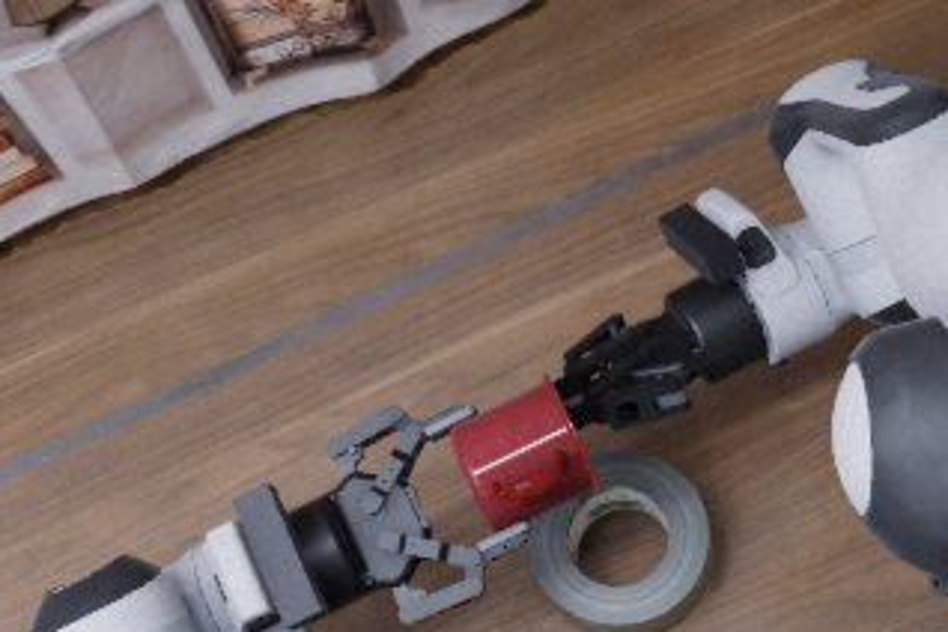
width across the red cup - 0.079 metres
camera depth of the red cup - 1.061 metres
